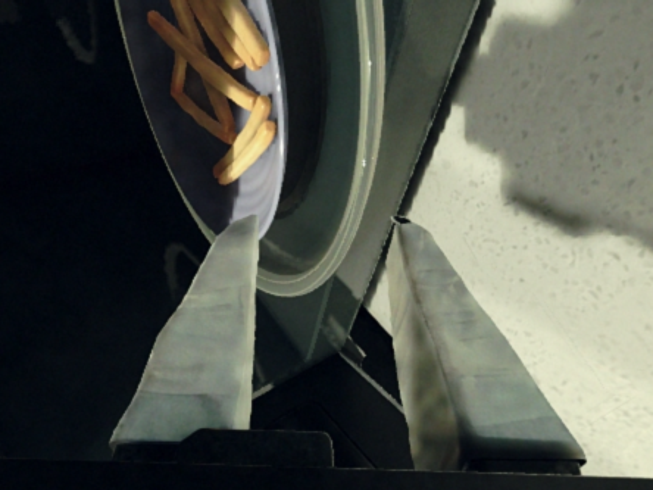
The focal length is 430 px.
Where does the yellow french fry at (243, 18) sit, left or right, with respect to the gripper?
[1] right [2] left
2
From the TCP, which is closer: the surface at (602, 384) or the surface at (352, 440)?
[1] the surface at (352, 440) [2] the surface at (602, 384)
2
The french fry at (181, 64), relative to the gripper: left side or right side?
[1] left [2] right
1
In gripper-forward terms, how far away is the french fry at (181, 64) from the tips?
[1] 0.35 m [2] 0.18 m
2
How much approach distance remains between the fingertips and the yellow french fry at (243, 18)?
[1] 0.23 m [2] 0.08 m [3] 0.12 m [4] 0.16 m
3
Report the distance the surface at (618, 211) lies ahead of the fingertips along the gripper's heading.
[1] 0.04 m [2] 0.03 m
1
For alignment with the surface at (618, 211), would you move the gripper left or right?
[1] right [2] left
1
